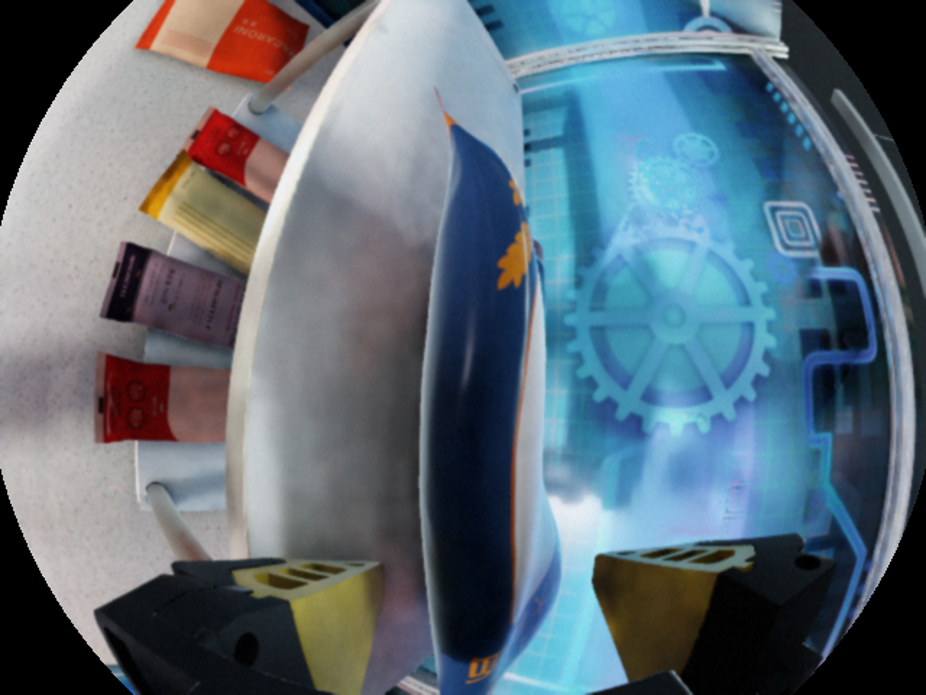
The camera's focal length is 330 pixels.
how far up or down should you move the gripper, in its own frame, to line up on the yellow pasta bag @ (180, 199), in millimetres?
234 millimeters up
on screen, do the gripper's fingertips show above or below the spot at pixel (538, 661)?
Above
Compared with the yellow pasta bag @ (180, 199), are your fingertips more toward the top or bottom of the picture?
Bottom
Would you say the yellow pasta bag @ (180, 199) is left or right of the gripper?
Left
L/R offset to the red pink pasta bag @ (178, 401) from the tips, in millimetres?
270 millimeters left
